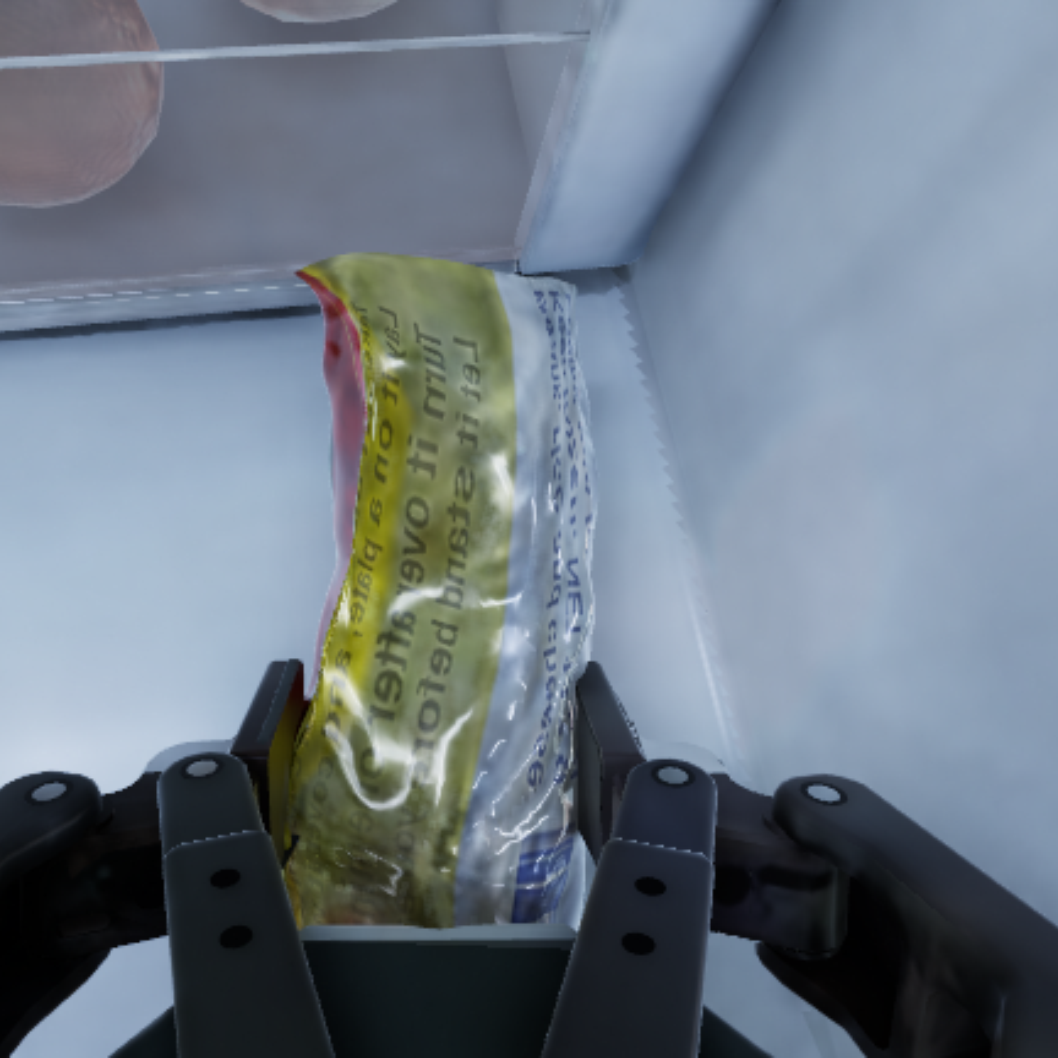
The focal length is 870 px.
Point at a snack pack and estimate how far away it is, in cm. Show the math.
Location: (466, 618)
Edges: (328, 591), (592, 596)
Apparent size = sqrt((592 - 328)^2 + (596 - 591)^2) = 264 px
Physical size ≈ 5.0 cm
Depth = focal length * physical size / apparent size = 870 * 5.0 / 264 = 16.5 cm
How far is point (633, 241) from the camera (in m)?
0.218
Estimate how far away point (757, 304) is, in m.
0.171
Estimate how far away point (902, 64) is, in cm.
12.4
